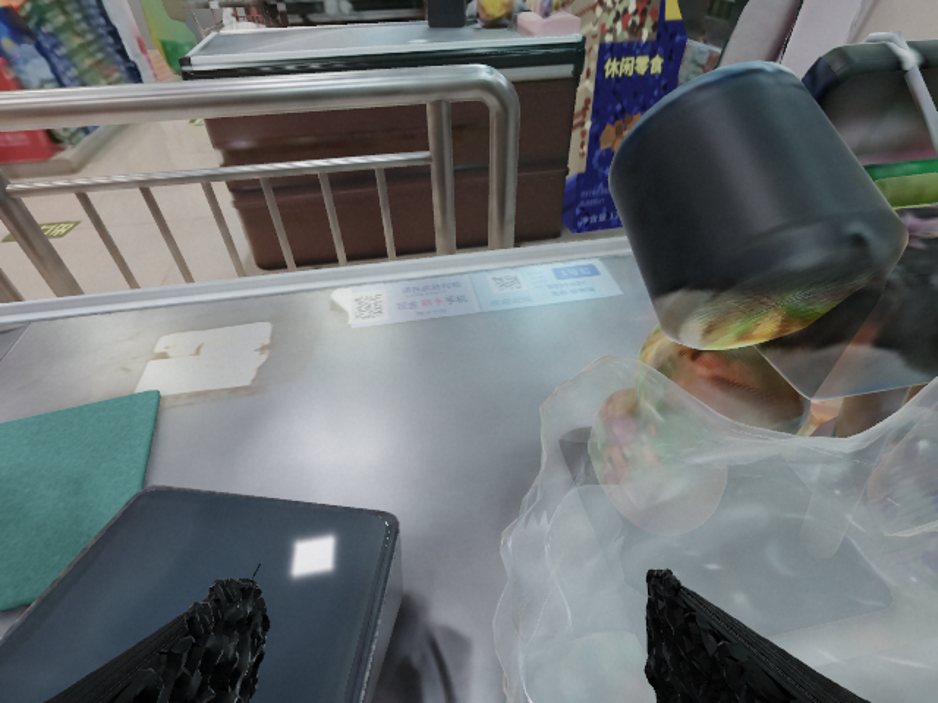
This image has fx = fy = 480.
Work out how far the gripper fingertips are from the surface at (422,472).
[A] 58.9cm [B] 30.2cm
-> B
To get the surface at (657,169) straight ahead of the gripper, up or down in its camera view?
[A] up [B] down
-> A
The surface at (657,169): how far in front of the fingers, along the direction the hand points?
[A] 39.1cm [B] 10.2cm [C] 19.9cm
-> B
What depth does the camera see the surface at (711,177) at?
[A] 22.6cm [B] 14.7cm
-> B
What lateral offset do the fingertips have to make up to be aligned with the surface at (711,177)?
[A] left by 7.9cm [B] right by 7.9cm
-> B
How far to the side of the end effector does the surface at (657,169) lie?
[A] right by 6.9cm [B] left by 6.9cm
-> A
My camera shows the surface at (711,177); should I move up or down in this frame to point straight at it?
[A] down [B] up
-> B
